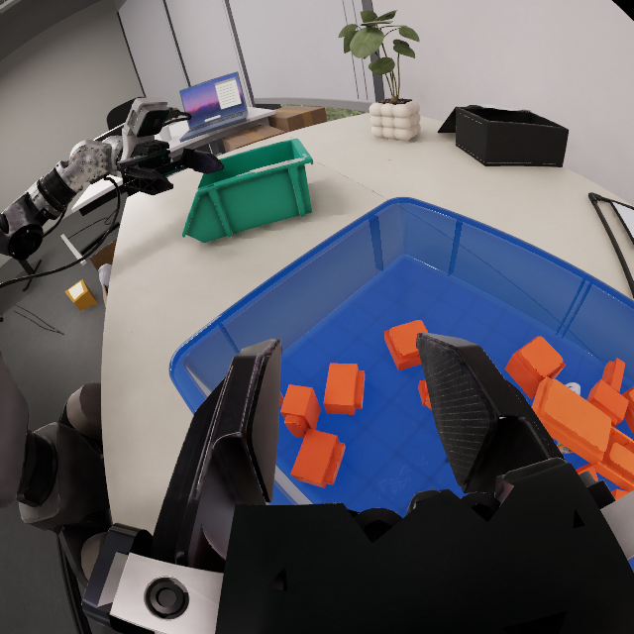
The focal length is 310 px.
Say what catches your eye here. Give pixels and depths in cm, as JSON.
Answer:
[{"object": "green plant", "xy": [392, 111], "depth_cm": 51.3}, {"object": "black box", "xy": [535, 146], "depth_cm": 39.6}, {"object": "long orange block", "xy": [557, 416], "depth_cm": 13.6}, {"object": "green bin", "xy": [244, 206], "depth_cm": 36.4}]

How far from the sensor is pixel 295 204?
0.378m

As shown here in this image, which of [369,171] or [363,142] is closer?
[369,171]

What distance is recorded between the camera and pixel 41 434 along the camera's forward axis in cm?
26.7

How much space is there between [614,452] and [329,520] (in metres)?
0.229

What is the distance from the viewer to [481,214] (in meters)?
0.338

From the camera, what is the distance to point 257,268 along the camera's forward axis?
33.1cm

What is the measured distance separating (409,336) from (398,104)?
0.530m

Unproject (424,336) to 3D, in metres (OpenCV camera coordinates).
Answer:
(0.035, 0.006, 0.097)

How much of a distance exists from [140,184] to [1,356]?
0.242 m

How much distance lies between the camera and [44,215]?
30.9 centimetres

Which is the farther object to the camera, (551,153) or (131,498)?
(551,153)

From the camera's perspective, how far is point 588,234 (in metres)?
0.285

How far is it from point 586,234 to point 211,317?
0.467 metres

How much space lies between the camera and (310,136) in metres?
0.671

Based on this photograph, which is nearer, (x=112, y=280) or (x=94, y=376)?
(x=112, y=280)

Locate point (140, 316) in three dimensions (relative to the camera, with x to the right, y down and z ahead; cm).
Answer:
(-20.2, -0.1, 31.5)

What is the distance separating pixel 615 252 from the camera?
0.256 m
